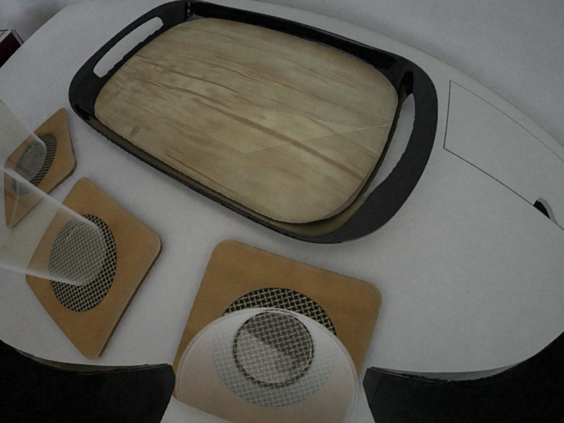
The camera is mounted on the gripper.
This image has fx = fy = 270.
Input: The surface at [217, 313] from the square coaster at [62, 144], distance? (in inches)
Output: About 12.0 inches
Input: Could you estimate how far the clear glass at [56, 237] is from the camera? (in inches)
Output: About 5.7 inches
Input: Please verify whether the lens is less than 20 inches from the square coaster at [62, 144].
Output: Yes
Input: Give me the depth of the surface at [339, 280]. (in inches)
Output: About 8.2 inches
